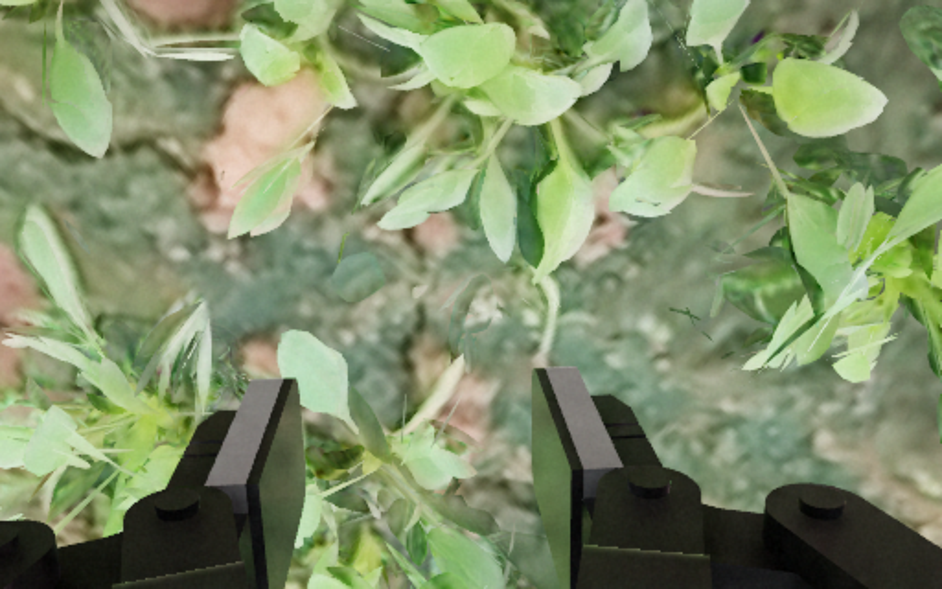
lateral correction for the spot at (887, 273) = Right: 12.5 centimeters
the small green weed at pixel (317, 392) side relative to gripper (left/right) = Left
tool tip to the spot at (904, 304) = 17.8 centimeters
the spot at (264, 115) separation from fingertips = 13.5 centimeters
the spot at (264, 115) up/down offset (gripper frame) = Up: 3.5 centimeters
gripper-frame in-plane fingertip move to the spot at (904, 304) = Right: 13.6 centimeters and down: 1.8 centimeters
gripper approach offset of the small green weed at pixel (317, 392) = 9.8 centimeters
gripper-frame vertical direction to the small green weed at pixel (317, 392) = Down
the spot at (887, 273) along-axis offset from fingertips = 10.4 centimeters
